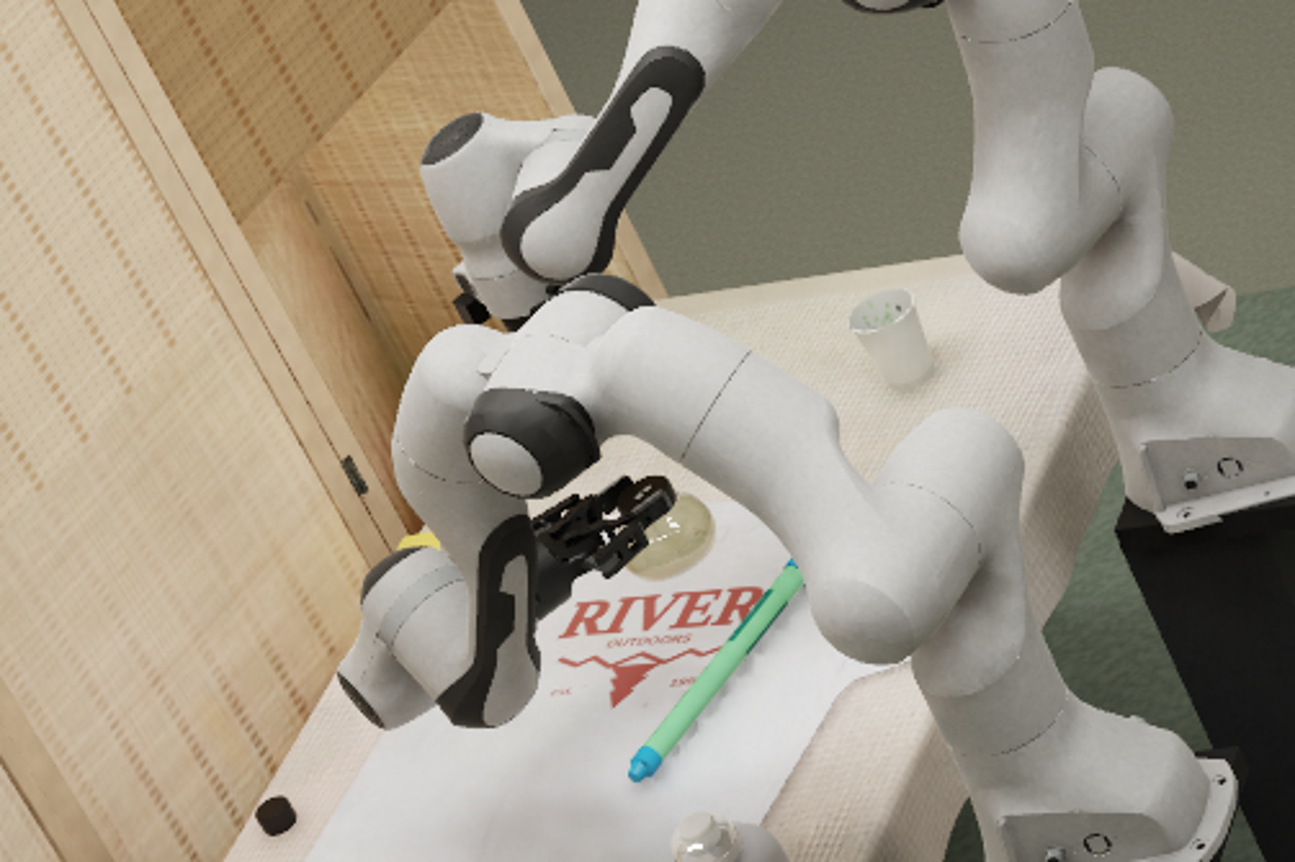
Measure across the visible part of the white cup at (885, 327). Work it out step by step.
True size ≈ 10.2 cm
Edges: (875, 293), (905, 390)
Size in pixels = √((905 − 875)² + (390 − 293)²) = 102 px
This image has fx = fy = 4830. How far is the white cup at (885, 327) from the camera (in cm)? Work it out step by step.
Distance = focal length × true size ÷ size in pixels = 4830 × 10.2 ÷ 102 = 483.0 cm
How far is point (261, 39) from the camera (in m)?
4.878
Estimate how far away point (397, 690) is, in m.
4.329
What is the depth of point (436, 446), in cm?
405.7
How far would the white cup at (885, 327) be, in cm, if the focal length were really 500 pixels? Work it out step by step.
Distance = focal length × true size ÷ size in pixels = 500 × 10.2 ÷ 102 = 50.0 cm
